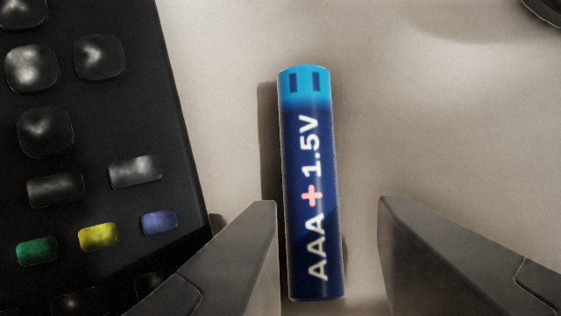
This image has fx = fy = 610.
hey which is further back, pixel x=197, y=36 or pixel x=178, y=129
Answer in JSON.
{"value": "pixel x=197, y=36"}
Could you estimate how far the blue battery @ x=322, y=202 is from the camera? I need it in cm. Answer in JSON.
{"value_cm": 11.7}
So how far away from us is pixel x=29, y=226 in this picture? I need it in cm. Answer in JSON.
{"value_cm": 10.2}
